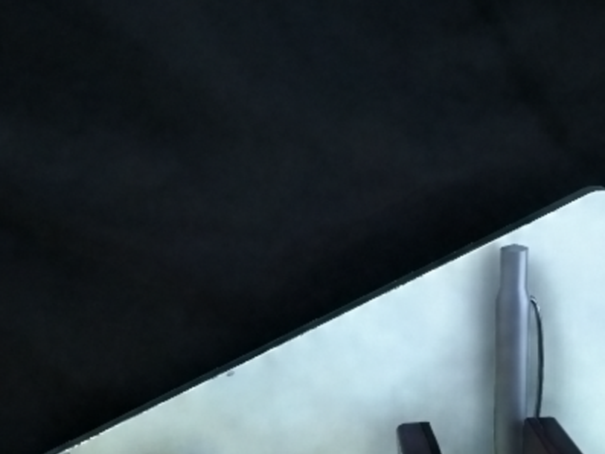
From the lens, pixel (x=185, y=116) is about 164 millimetres away.
Between pixel (x=503, y=270) and pixel (x=20, y=431), the greater distance from the camera belongs to pixel (x=20, y=431).
Comparing how far pixel (x=467, y=148) and pixel (x=51, y=433) are from the camera, the nearer is pixel (x=467, y=148).
